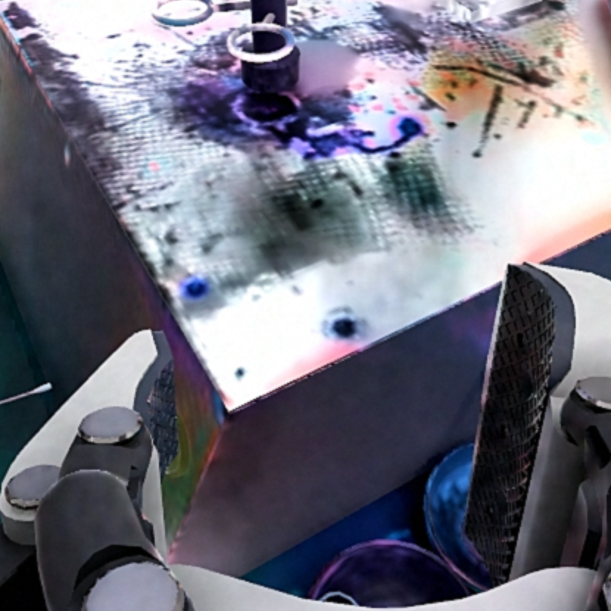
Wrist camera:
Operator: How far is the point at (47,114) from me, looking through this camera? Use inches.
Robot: Close to 11.8 in.
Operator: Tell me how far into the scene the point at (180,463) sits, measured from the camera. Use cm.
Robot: About 21.9 cm.
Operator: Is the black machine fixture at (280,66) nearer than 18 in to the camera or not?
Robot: yes
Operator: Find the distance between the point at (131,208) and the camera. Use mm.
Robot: It's 247 mm away.
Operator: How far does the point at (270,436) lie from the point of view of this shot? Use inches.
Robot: Roughly 8.5 in from the viewpoint.
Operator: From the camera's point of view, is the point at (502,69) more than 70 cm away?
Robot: no
